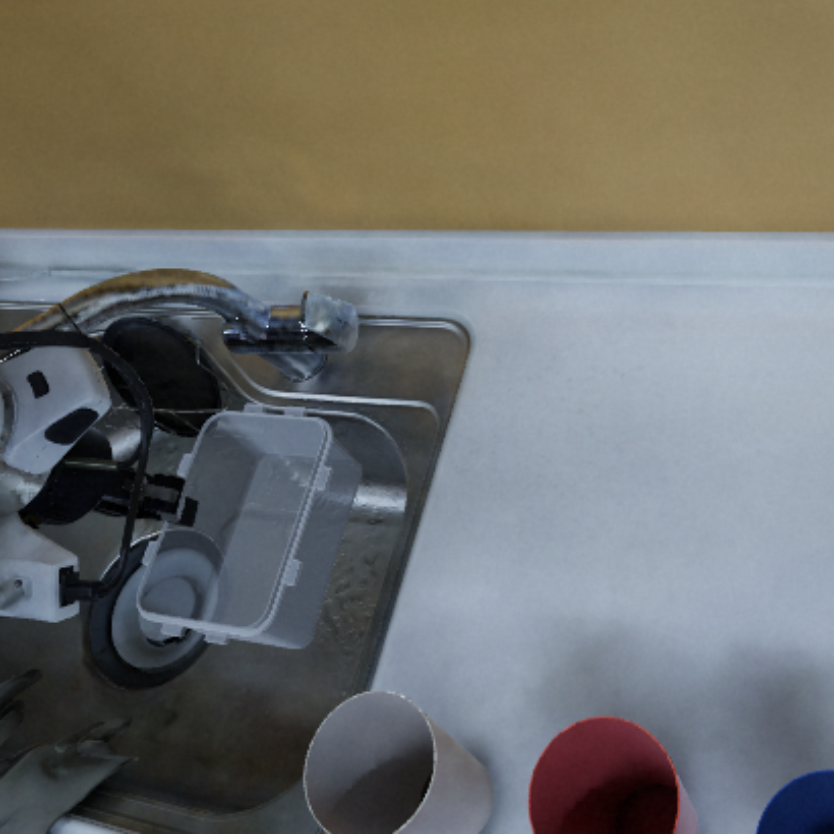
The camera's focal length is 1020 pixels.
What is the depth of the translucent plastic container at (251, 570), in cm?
80.3
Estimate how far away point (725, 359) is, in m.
0.888
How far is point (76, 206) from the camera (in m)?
1.104
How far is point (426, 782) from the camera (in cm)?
77.5
